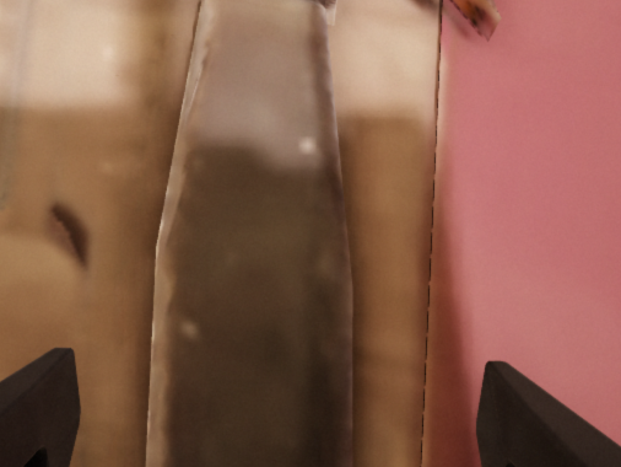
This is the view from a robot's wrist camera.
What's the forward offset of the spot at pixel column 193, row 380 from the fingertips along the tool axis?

1.8 centimetres

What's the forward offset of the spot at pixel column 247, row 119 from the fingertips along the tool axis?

5.3 centimetres

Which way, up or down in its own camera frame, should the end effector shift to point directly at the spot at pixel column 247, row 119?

Up

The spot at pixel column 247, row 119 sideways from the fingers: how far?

0.8 centimetres to the left

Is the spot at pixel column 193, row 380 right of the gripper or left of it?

Left

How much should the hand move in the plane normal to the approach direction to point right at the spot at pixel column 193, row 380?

1.7 centimetres to the left, 1.5 centimetres down

